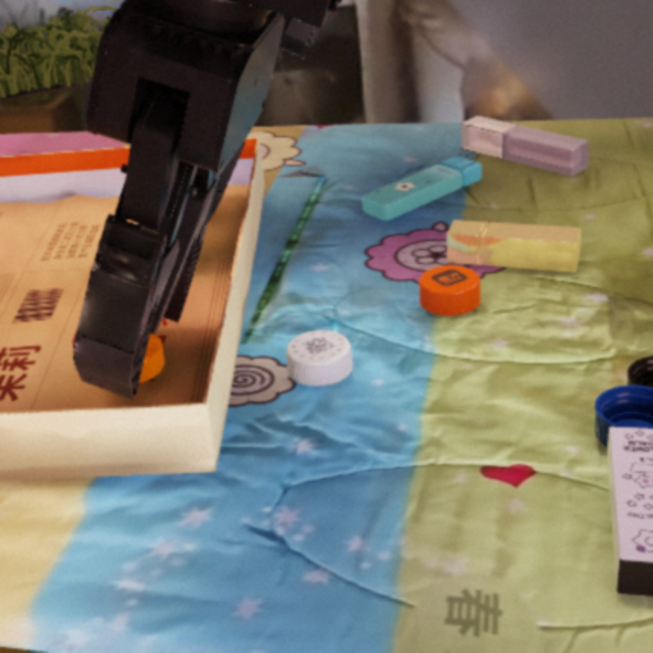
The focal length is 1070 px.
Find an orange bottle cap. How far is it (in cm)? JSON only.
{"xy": [447, 299], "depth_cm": 52.8}
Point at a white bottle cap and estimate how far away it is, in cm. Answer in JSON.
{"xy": [328, 350], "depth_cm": 49.3}
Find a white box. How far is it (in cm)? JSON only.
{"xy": [641, 485], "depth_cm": 38.2}
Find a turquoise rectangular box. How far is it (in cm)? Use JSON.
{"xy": [434, 179], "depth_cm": 65.0}
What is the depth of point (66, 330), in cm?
55.6
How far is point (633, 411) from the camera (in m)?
0.443
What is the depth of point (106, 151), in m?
0.699
